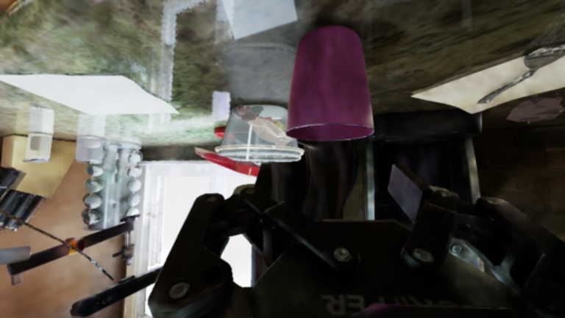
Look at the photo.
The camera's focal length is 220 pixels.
| camera range to the purple cup at x=341, y=87 | 6.4 inches |
| pixel x=252, y=185 depth estimate | 5.1 inches |
| distance from camera to the red kitchen utensil at x=246, y=169 | 12.9 inches |
| est. distance the clear plastic bowl at x=256, y=132 to the purple cup at x=341, y=87 | 8.2 inches |
